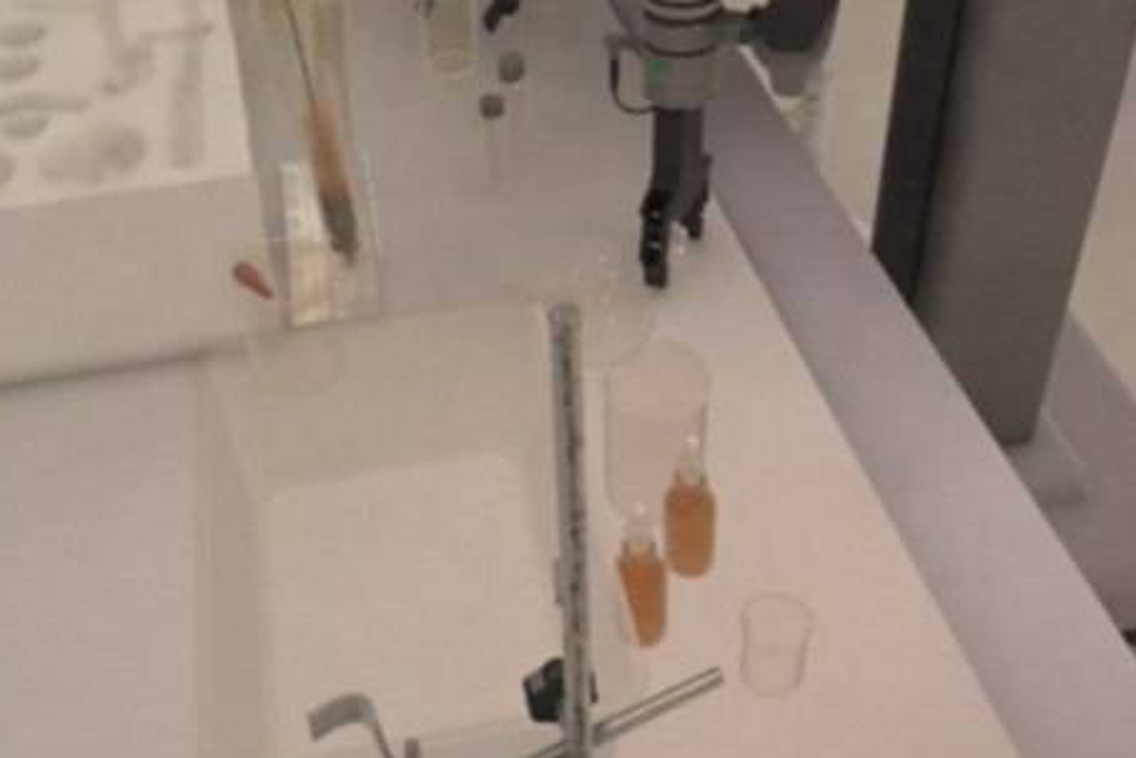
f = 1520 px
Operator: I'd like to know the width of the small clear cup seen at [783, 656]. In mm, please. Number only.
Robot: 38
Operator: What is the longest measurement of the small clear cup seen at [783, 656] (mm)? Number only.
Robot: 61
